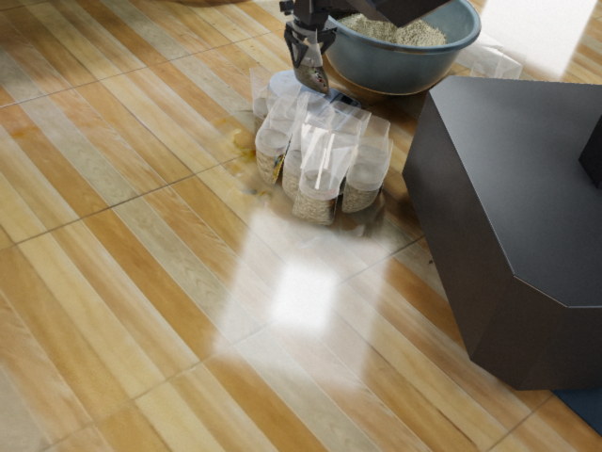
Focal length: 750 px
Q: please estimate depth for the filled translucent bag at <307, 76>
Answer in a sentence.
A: It's about 170cm away.
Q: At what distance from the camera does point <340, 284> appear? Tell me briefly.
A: Depth: 138cm.
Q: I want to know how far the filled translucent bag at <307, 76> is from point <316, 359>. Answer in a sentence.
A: I get 72cm.
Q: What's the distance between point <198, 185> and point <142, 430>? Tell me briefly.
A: Somewhere around 57cm.
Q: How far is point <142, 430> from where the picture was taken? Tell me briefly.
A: Roughly 110cm.
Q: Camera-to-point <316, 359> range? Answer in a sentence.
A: The depth is 125cm.
